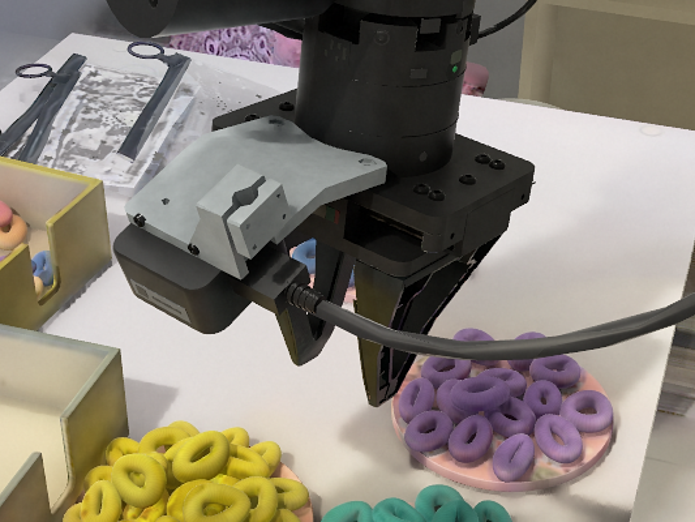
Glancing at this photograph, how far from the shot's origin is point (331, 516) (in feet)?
1.786

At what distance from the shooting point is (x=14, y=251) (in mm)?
642

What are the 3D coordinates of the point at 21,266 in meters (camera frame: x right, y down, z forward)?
(-0.157, 0.003, 0.645)

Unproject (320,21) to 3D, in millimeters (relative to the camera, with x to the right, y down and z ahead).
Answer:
(-9, -78, 440)

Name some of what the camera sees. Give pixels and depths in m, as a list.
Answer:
- yellow hair ring [106,488]: 0.535 m
- purple hair tie [605,411]: 0.600 m

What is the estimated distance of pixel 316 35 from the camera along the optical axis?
17.42 inches

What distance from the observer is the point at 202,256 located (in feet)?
1.358

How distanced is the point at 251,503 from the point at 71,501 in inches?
2.98

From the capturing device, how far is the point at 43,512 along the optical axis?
53.6 centimetres

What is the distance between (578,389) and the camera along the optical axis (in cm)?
62.5

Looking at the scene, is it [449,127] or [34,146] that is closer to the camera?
[449,127]

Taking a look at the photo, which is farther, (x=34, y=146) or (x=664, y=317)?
(x=34, y=146)

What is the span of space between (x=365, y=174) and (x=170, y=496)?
0.183m

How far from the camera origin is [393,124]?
1.456 ft

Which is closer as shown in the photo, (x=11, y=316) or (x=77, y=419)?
(x=77, y=419)

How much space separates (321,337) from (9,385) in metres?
0.164

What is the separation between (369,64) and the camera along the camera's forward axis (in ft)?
1.425

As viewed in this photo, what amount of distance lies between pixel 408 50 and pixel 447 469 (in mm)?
217
